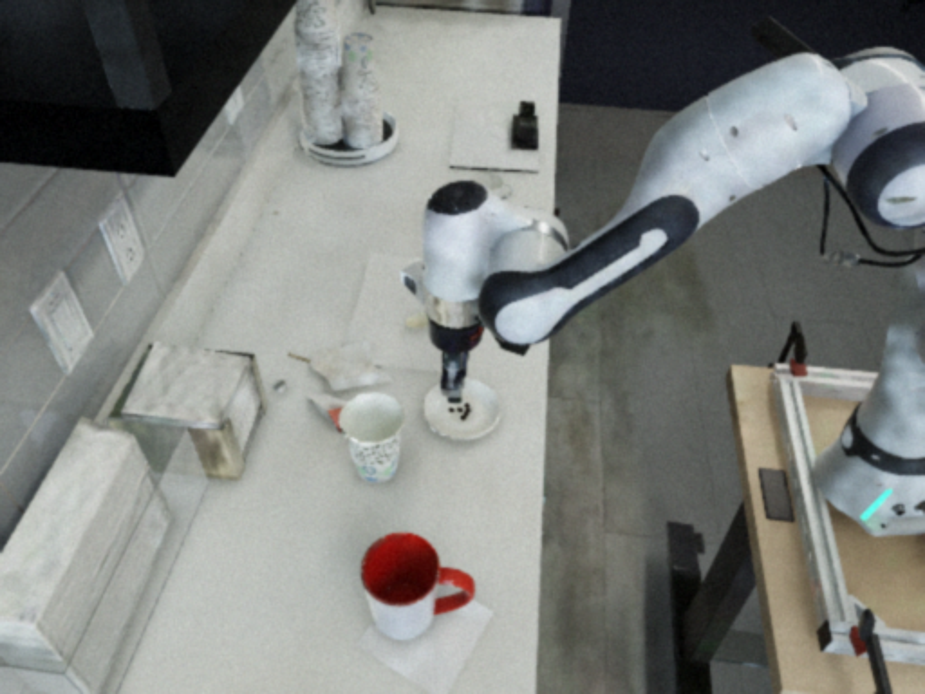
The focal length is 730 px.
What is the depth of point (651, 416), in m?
2.25
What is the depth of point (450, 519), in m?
1.00
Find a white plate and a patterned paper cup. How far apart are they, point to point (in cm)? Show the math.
White plate: pixel (457, 429), depth ≈ 110.7 cm
Patterned paper cup: pixel (371, 452), depth ≈ 97.3 cm
Gap across the image ≈ 11.5 cm
Depth gap = 110.7 − 97.3 = 13.4 cm
Distance = √(gap across the image² + depth gap²) = √(11.5² + 13.4²) = 17.7 cm
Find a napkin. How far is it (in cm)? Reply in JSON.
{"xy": [416, 662], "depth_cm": 86.7}
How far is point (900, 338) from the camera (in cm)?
95.8
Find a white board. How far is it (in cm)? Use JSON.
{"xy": [477, 141], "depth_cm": 168.5}
